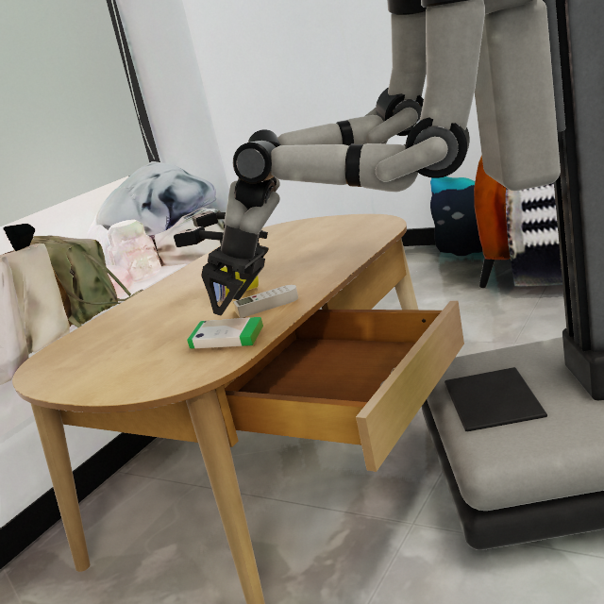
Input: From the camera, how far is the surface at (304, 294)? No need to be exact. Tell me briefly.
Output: About 5 ft.
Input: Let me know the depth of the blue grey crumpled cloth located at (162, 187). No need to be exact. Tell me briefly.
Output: Close to 7 ft.
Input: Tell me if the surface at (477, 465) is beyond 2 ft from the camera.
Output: yes
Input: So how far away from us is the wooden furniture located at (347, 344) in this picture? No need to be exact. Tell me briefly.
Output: Approximately 5 ft.
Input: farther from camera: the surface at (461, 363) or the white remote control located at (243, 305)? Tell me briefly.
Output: I'd go with the surface at (461, 363).
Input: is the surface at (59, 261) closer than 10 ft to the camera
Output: yes
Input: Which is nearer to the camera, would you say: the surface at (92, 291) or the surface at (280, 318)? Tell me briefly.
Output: It's the surface at (280, 318).
